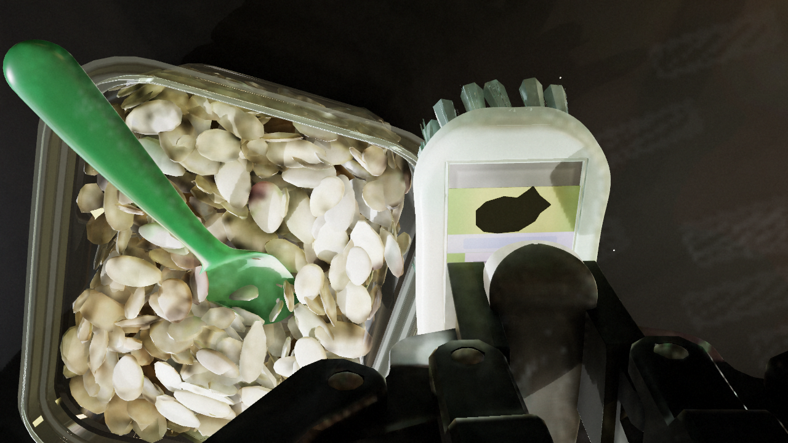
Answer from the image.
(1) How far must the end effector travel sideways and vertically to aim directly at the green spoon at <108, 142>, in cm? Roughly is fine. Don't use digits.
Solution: Left eleven centimetres, up one centimetre.
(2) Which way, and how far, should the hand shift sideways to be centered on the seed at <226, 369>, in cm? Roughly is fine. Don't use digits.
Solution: Left nine centimetres.
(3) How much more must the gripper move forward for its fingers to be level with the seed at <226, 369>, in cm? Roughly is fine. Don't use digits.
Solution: Fourteen centimetres.
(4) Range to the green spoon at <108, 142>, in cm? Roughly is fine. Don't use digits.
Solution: Twenty-seven centimetres.
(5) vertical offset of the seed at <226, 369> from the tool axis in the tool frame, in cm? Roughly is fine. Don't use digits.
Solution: Down ten centimetres.
